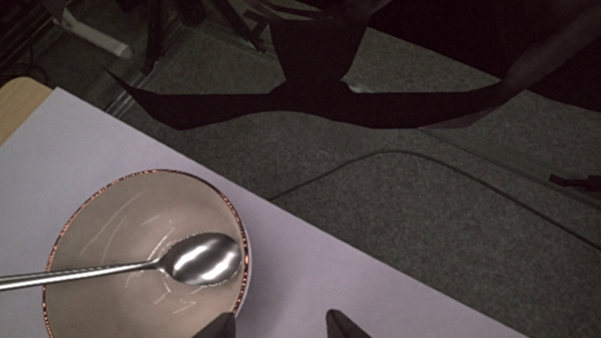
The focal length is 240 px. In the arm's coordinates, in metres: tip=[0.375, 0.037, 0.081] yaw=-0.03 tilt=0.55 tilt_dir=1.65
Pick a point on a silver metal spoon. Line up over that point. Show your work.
Silver metal spoon: at (191, 261)
Where the gripper would land: (287, 301)
Error right in the picture ~ -0.067 m
Error up in the picture ~ 0.027 m
Picture right, in the arm's axes = (cos(yaw), sin(yaw)) = (cos(-0.03), sin(-0.03)) = (1.000, -0.030)
Picture up, in the arm's axes = (-sin(yaw), cos(yaw)) = (0.030, 1.000)
Move = error right * picture right + error up * picture up = -0.067 * (1.000, -0.030) + 0.027 * (0.030, 1.000) = (-0.066, 0.029) m
Goal = tip + move = (0.375, 0.037) + (-0.066, 0.029) = (0.309, 0.066) m
Distance to move = sqrt((-0.066)**2 + 0.029**2) = 0.072 m
Lined up before the move (within 0.02 m)? 0.072 >= 0.02, so no
